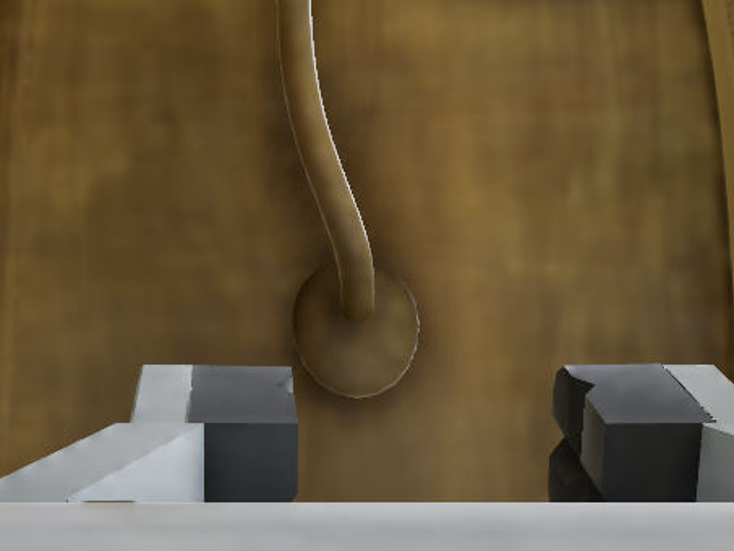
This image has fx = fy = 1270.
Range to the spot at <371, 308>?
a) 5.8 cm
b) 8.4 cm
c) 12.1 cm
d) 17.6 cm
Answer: d) 17.6 cm
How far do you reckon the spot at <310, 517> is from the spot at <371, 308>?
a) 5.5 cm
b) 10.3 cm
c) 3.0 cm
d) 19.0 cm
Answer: b) 10.3 cm
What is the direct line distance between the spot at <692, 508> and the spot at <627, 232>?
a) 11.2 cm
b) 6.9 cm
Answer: a) 11.2 cm
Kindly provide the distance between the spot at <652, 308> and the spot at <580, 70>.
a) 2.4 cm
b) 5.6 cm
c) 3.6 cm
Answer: c) 3.6 cm
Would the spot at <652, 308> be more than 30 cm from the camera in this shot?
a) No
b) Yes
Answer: a) No
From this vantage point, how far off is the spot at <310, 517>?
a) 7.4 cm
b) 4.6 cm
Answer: a) 7.4 cm
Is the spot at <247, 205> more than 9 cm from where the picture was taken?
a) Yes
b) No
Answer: a) Yes
